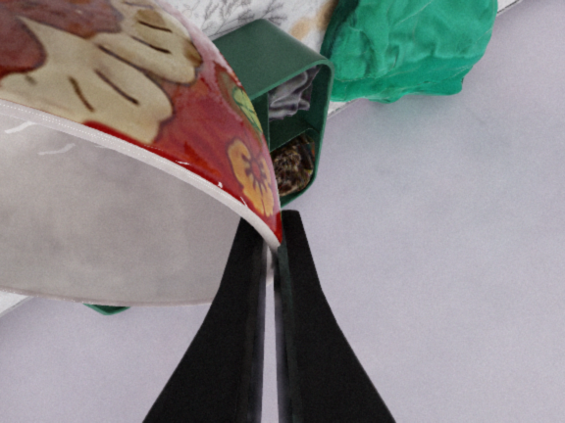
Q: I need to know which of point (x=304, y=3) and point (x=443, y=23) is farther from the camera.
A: Between point (x=304, y=3) and point (x=443, y=23), the greater distance from the camera belongs to point (x=443, y=23).
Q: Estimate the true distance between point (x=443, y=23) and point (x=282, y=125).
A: Measured point to point, point (x=443, y=23) and point (x=282, y=125) are 24.0 cm apart.
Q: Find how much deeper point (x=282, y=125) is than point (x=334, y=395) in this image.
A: How much farther point (x=282, y=125) is than point (x=334, y=395) from the camera: 37.8 cm.
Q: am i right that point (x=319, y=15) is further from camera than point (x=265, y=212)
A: Yes.
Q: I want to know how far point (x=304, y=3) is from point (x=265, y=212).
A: Between point (x=304, y=3) and point (x=265, y=212), the distance is 37.9 cm.
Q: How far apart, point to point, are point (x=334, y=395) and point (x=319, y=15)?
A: The estimated distance from point (x=319, y=15) to point (x=334, y=395) is 42.9 cm.
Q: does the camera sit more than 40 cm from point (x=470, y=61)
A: Yes.
